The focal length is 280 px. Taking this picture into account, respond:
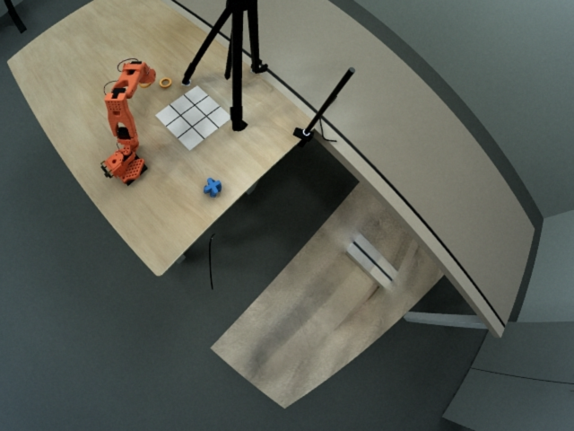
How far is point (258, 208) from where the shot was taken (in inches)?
62.62

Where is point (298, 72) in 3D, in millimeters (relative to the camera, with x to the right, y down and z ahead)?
(44, -560, 1018)

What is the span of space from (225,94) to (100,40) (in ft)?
1.973

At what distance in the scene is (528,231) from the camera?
123.9 cm

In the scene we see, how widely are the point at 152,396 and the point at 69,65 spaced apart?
159.9 cm

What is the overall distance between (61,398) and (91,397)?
0.704 ft

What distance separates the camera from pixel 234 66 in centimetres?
65.5

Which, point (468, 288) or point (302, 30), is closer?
point (468, 288)

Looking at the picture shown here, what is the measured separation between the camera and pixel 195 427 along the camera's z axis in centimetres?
120.1

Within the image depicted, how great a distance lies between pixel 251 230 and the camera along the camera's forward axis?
1.551 meters

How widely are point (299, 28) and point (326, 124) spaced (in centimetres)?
52.9

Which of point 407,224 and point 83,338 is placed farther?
point 83,338

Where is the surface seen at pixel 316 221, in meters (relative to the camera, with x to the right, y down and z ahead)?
(0.171, 0.034, 1.665)

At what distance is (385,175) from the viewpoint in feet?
3.300

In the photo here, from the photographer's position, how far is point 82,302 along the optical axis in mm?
1204

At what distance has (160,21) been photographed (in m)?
0.886

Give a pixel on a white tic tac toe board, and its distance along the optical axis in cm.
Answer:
[181, 121], 81.3 cm
